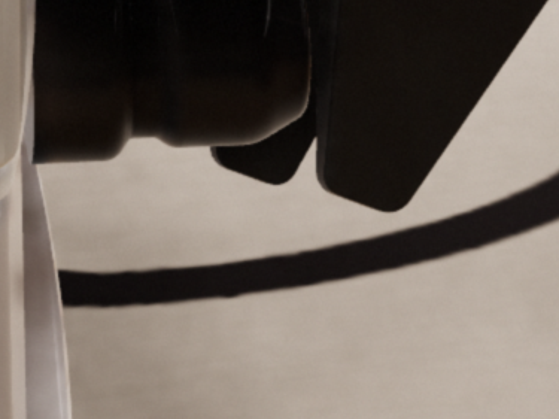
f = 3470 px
1. Figure out whether pixel (x=114, y=301) or pixel (x=114, y=140) is nearer the camera. Tell me briefly.
The nearer one is pixel (x=114, y=140).
2. How far away does pixel (x=546, y=407) sit from the point where this was shot? Round it. Tell me briefly.
Pixel (x=546, y=407) sits about 20 inches away.
3. What's the depth of pixel (x=312, y=324) in this frame? Round it. Tell me briefly.
21 inches, roughly.
4. distance from camera to pixel (x=550, y=233)? Round it. Tell me briefly.
22 inches.
5. What's the distance to pixel (x=479, y=111) from the camera position? Round it. Tell me briefly.
Close to 23 inches.
